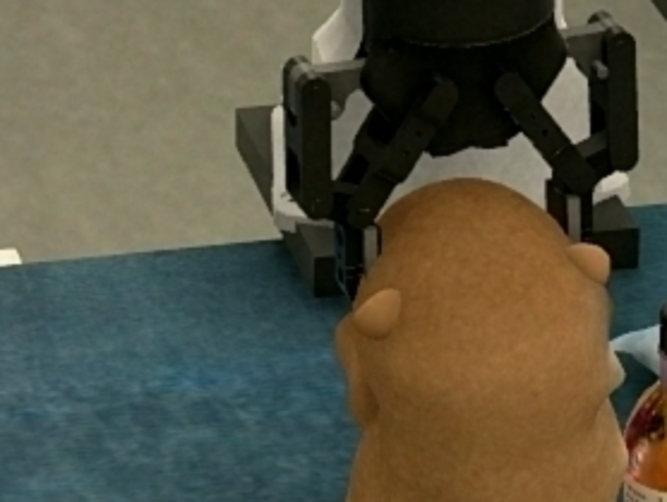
### Distance between the brown plush toy @ (469, 323) and the point at (625, 159) please
Options: 0.30 meters | 0.10 meters | 0.17 meters
0.10 meters

### Estimate the camera's range to the brown plush toy @ (469, 323).
Options: 2.15 meters | 3.95 meters
2.15 meters

### Where along the depth axis is the point at (490, 202), counting from the camera?
Options: 2.18 meters | 8.77 meters | 4.37 meters
2.18 meters

### camera to the point at (154, 315) distance pls
Options: 2.81 meters | 4.96 meters
2.81 meters

